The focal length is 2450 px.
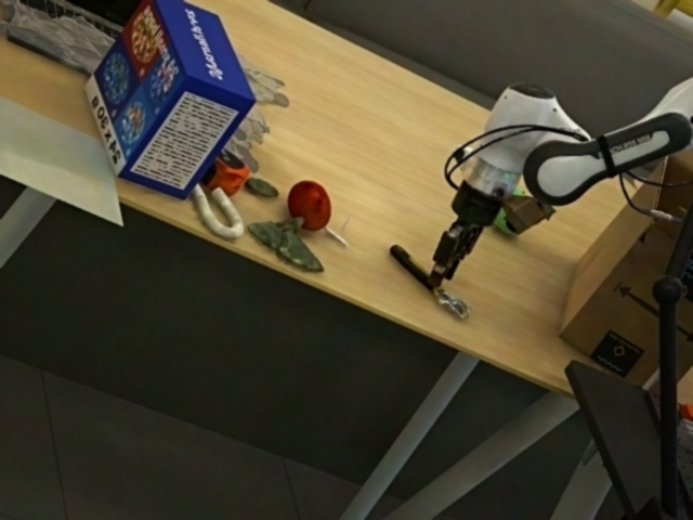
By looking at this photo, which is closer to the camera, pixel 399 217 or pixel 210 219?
pixel 210 219

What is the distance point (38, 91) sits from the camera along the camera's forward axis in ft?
12.027

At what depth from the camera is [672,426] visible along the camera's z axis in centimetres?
341.8

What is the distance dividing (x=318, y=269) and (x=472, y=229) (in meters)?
0.294

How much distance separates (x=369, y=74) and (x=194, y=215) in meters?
0.921

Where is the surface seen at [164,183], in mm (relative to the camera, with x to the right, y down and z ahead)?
(-271, -113, 3636)

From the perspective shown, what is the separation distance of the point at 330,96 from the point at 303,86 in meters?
0.060

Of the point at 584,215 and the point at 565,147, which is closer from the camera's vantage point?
the point at 565,147

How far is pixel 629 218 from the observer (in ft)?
13.749

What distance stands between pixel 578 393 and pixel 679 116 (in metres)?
0.453

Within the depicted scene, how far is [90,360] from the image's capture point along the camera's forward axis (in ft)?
16.784

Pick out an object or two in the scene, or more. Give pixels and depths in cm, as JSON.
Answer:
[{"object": "crumpled plastic wrap", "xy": [59, 31], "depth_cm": 380.5}, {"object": "plush radish", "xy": [309, 217], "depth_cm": 379.9}, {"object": "shifting spanner", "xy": [414, 269], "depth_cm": 392.5}, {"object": "white rope", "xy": [233, 218], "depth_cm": 368.7}]

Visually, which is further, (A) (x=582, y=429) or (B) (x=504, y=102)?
(A) (x=582, y=429)

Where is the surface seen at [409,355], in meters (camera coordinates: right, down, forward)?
(0.137, 0.207, 5.294)

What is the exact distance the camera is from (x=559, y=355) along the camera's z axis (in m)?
4.030

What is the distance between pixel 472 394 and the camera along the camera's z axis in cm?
540.2

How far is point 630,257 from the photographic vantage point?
4004 millimetres

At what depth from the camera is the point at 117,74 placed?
3686 millimetres
